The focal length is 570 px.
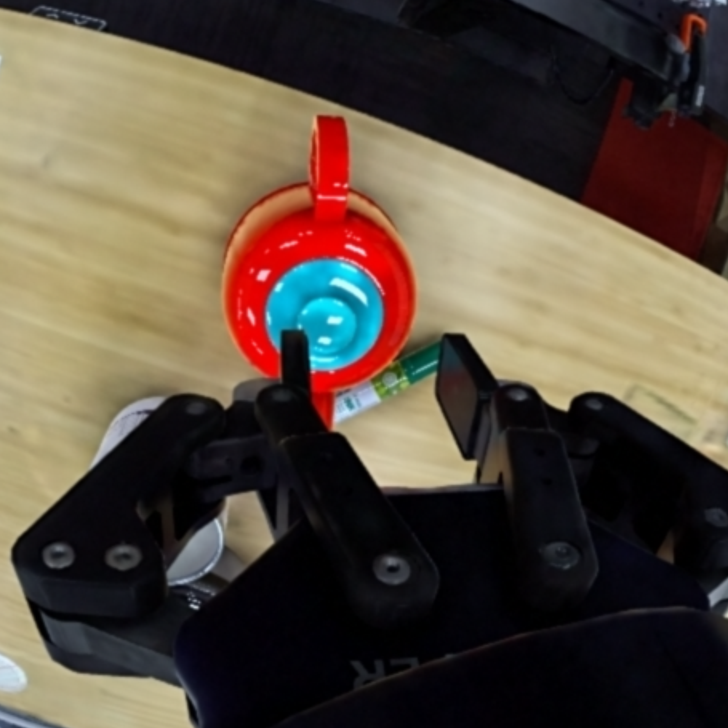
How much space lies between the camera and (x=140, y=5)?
0.961 m

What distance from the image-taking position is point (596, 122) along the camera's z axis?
3.962 feet

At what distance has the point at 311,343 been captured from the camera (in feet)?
0.853

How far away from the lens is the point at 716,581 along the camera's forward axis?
0.088 metres

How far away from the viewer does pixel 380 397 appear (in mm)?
368

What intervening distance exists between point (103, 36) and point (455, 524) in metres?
0.320

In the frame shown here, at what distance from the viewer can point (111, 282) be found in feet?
1.085

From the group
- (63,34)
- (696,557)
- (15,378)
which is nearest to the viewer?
(696,557)

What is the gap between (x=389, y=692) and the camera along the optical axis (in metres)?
0.043

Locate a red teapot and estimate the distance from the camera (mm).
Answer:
[314,216], 255 mm

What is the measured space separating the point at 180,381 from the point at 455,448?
20.3 cm

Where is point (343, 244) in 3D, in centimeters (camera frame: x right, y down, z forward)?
(-0.9, -5.5, 25.8)

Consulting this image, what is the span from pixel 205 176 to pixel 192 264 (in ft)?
0.181

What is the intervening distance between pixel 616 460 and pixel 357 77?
115.5 centimetres

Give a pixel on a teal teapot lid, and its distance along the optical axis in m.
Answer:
[328,295], 0.262 m

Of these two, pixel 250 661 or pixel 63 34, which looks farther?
pixel 63 34

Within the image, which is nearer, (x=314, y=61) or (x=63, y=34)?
(x=63, y=34)

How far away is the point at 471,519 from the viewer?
0.096 m

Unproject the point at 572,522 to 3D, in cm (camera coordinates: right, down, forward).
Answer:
(3.3, 2.6, 8.5)
